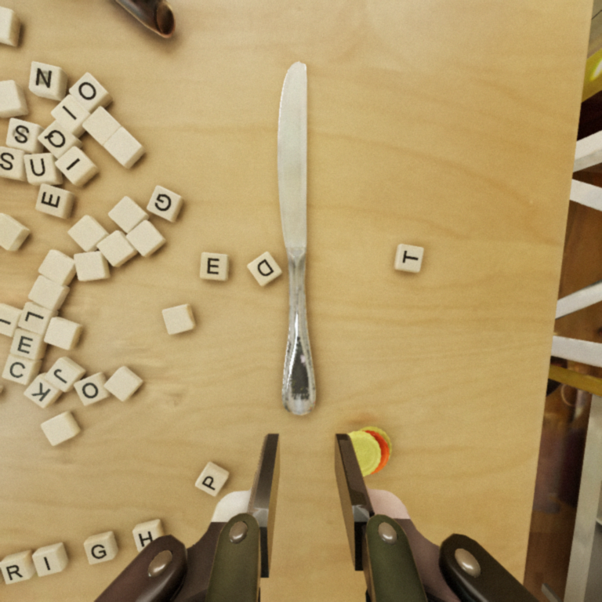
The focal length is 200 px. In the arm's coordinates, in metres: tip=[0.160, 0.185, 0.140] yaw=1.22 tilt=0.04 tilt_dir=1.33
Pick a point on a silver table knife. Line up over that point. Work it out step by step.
Silver table knife: pixel (289, 119)
Going straight down, the gripper lands at: (303, 403)
Error right in the picture ≈ -0.009 m
Error up in the picture ≈ 0.206 m
Picture right, in the arm's axes = (cos(yaw), sin(yaw)) = (cos(1.22), sin(1.22)) = (0.344, 0.939)
Picture up, in the arm's axes = (-sin(yaw), cos(yaw)) = (-0.939, 0.344)
Move = error right * picture right + error up * picture up = -0.009 * (0.344, 0.939) + 0.206 * (-0.939, 0.344) = (-0.197, 0.062) m
New position = tip + move = (0.160, 0.185) + (-0.197, 0.062) = (-0.037, 0.247) m
Length of the move = sqrt((-0.197)^2 + 0.062^2) = 0.207 m
Lined up before the move (within 0.02 m)? 0.207 >= 0.02, so no
